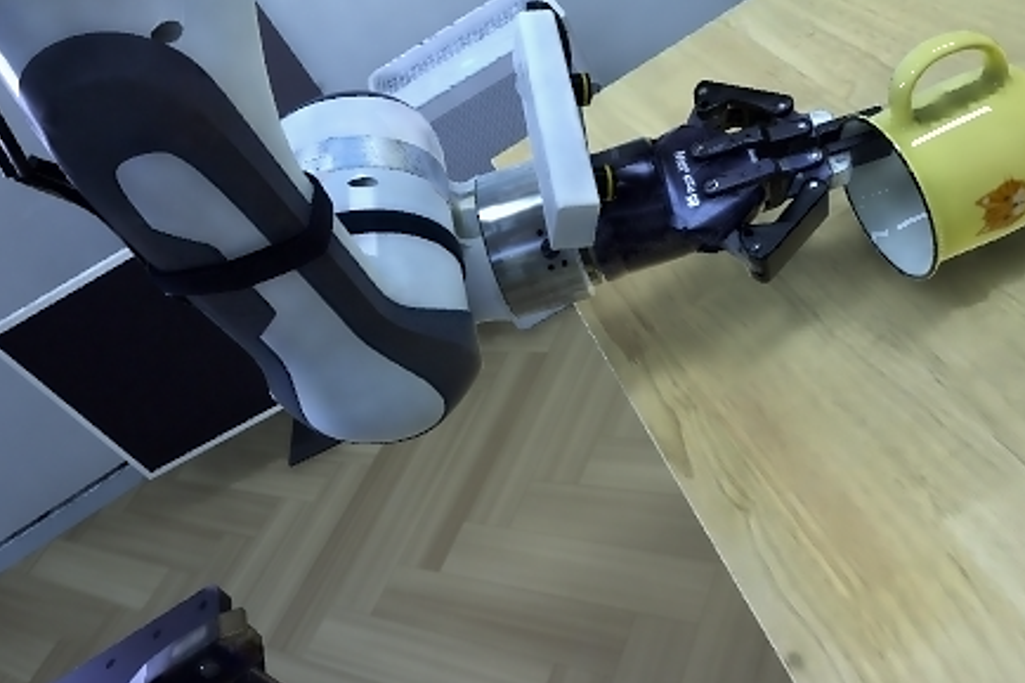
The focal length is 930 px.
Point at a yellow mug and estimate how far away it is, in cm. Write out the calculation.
Location: (978, 147)
Opposite edges: (902, 59), (998, 236)
Span in the image = sqrt((998 - 902)^2 + (236 - 59)^2) = 201 px
Actual span: about 10.5 cm
Distance from the camera = focal length * actual span / span in the image = 930 * 10.5 / 201 = 48.6 cm
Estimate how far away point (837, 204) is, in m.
0.595
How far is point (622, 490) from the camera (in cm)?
142.7
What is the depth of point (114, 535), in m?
1.999
